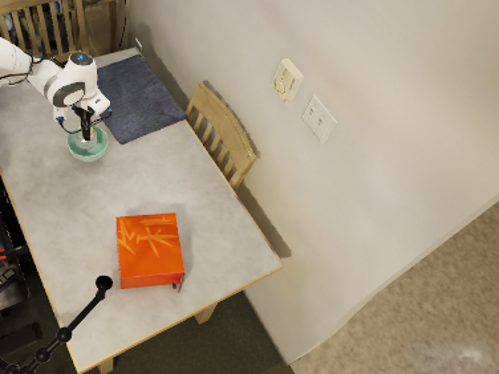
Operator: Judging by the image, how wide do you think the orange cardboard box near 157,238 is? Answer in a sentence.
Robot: The breadth of the orange cardboard box near 157,238 is about 0.20 metres.
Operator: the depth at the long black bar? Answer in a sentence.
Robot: From the lens, the long black bar is about 1.46 metres away.
